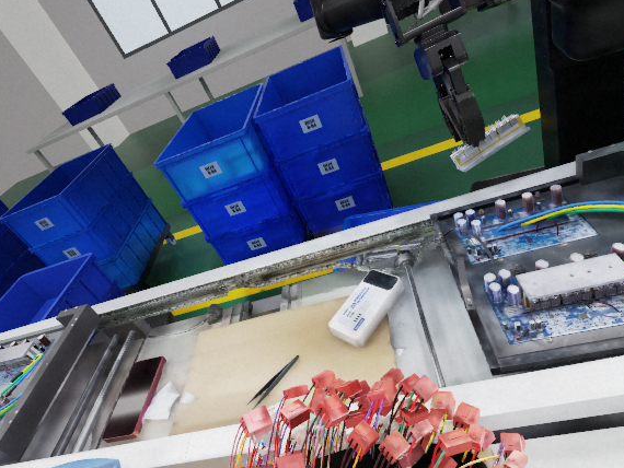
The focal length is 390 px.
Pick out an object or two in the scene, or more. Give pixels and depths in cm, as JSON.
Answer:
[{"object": "heat sink", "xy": [486, 147], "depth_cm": 61.9}, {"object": "blue circuit board", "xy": [573, 315], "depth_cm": 47.9}, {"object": "smartphone", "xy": [150, 376], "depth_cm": 79.6}]

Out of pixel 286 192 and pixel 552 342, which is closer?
pixel 552 342

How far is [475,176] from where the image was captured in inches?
76.93

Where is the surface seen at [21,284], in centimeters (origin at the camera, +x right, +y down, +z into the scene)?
(-125.9, 21.6, 162.5)

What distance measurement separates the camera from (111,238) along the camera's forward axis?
1.990 m

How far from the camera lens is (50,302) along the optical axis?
169.2 centimetres

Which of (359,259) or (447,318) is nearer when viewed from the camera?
(447,318)

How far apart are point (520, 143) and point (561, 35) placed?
53.73 inches

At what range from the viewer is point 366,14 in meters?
0.683

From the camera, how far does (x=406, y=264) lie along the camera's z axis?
74.1 centimetres

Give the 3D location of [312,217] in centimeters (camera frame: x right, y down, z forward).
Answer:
(-0.3, -8.4, 178.7)

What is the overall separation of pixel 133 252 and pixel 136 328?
136.9cm

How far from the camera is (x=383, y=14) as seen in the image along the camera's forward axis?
0.654m

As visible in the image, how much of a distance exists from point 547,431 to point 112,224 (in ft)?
6.763

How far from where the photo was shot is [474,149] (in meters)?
0.617

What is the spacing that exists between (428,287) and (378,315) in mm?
113

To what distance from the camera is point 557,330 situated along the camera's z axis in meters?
0.472

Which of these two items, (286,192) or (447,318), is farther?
(286,192)
